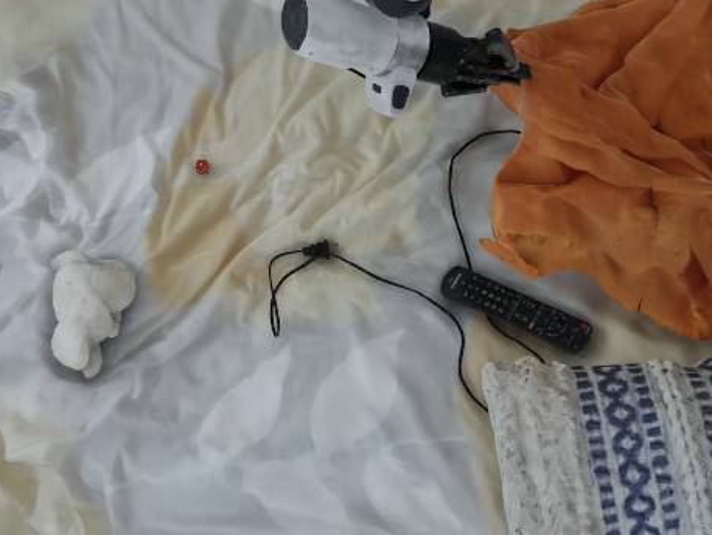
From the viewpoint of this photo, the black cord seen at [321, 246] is 3.29 metres away.
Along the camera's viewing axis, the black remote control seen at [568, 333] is 3.21 metres out.
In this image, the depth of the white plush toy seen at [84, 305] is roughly 3.21 metres.
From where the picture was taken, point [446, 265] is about 3.28 metres away.
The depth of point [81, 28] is 3.44 metres.
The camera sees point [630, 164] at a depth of 3.16 metres.
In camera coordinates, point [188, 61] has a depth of 3.41 metres.
